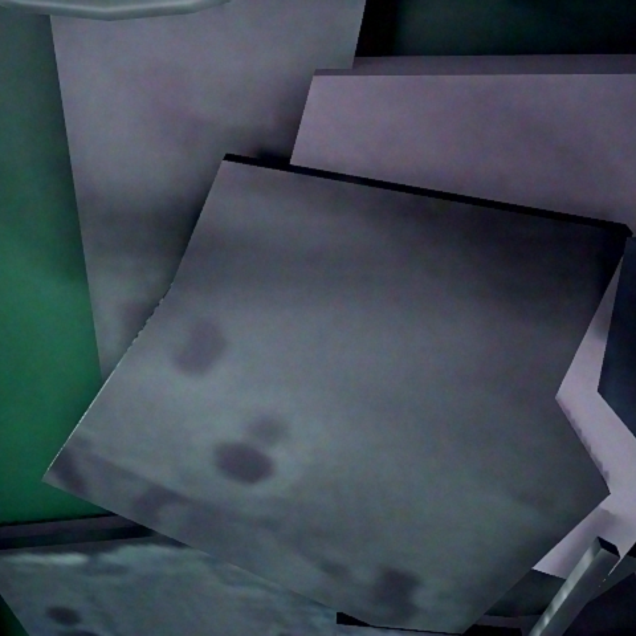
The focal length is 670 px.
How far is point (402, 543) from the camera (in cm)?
11.4
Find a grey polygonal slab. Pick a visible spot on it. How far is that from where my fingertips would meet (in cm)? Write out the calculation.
Where the fingertips would meet: pixel (277, 326), depth ≈ 8.0 cm
Grey polygonal slab: pixel (431, 465), depth ≈ 10.3 cm
Forward = object depth − fingertip depth = 10.3 − 8.0 = 2.3 cm
Right of the fingertips ≈ 2.4 cm
Down from the fingertips ≈ 2.2 cm
Total distance = √(forward² + right² + down²) = √(2.3² + 2.4² + 2.2²) = 4.0 cm
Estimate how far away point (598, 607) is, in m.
0.124
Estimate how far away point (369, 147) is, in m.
0.082
